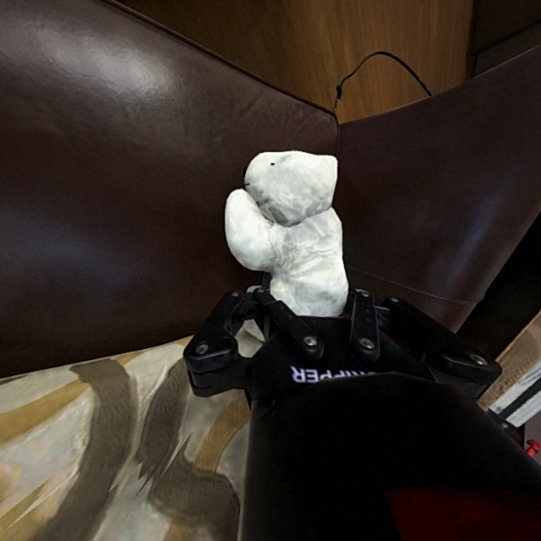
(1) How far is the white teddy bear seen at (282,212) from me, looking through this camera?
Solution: 124 mm.
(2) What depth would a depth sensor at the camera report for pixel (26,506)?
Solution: 83 mm.
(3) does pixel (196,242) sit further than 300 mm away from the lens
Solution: No.
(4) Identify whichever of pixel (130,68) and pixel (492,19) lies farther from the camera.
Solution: Pixel (492,19).
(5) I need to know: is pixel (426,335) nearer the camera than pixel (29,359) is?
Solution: Yes.
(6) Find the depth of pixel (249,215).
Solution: 126 mm.
